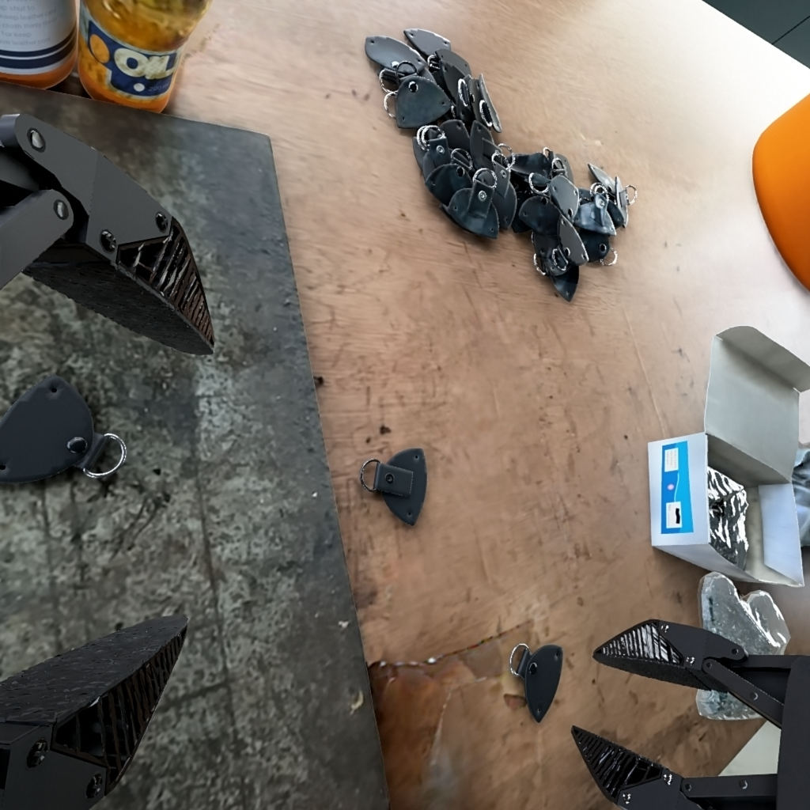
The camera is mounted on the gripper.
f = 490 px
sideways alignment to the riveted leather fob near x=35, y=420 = 4 inches left.
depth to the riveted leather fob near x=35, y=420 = 9 inches.
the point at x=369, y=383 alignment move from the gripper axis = 2 inches right; 3 inches up.
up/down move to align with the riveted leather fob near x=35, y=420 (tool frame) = 1 inch up.
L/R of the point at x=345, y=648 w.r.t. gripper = Right.
